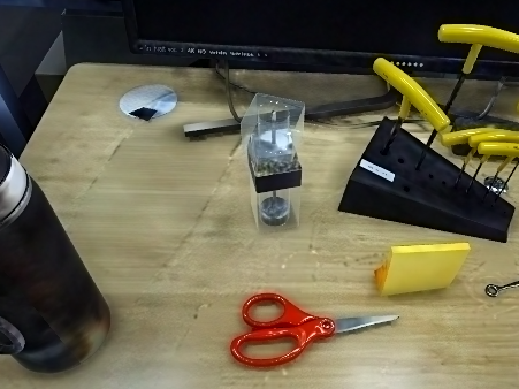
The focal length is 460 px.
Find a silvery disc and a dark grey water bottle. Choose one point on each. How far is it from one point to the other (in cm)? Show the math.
Silvery disc: at (142, 106), depth ≈ 64.1 cm
Dark grey water bottle: at (67, 314), depth ≈ 36.1 cm
Gap across the image ≈ 22.6 cm
Depth gap = 64.1 − 36.1 = 28.0 cm
Straight-line distance = √(gap across the image² + depth gap²) = √(22.6² + 28.0²) = 36.0 cm
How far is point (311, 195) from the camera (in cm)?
56.4
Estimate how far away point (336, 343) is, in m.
0.443
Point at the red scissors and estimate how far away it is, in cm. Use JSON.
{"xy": [300, 322], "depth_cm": 44.1}
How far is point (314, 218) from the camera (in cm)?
54.1
